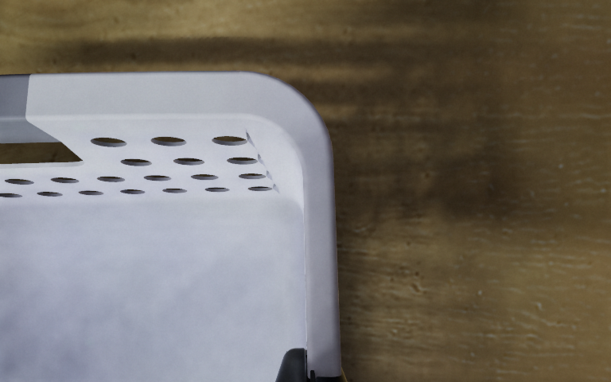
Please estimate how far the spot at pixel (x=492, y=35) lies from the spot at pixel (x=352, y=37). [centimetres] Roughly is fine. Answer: 6 centimeters
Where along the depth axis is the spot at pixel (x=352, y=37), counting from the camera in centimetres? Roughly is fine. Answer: 20 centimeters
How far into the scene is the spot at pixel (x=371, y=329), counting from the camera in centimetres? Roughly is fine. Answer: 18 centimeters
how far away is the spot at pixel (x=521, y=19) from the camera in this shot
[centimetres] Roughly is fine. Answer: 19 centimeters
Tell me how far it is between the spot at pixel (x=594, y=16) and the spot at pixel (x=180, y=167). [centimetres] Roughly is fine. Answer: 18 centimeters
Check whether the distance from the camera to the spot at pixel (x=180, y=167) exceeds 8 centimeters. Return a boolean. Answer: true
